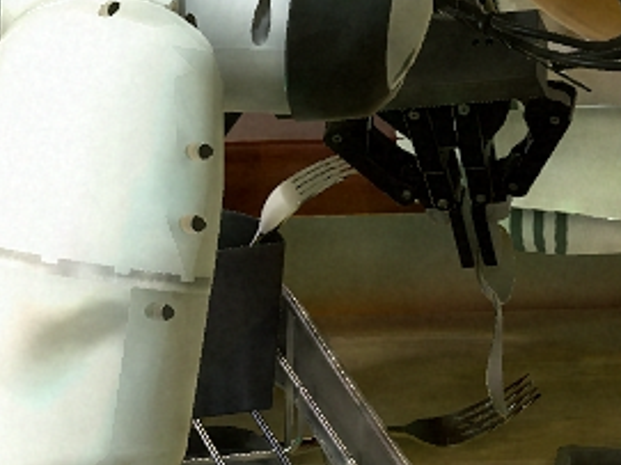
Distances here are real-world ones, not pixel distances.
* **point column 118, row 97 to point column 429, row 184 dist:** 2.3 ft
* **point column 381, row 161 to point column 271, row 81 dist:** 2.0 ft
* **point column 477, row 257 to point column 285, row 195 dist:** 0.5 ft
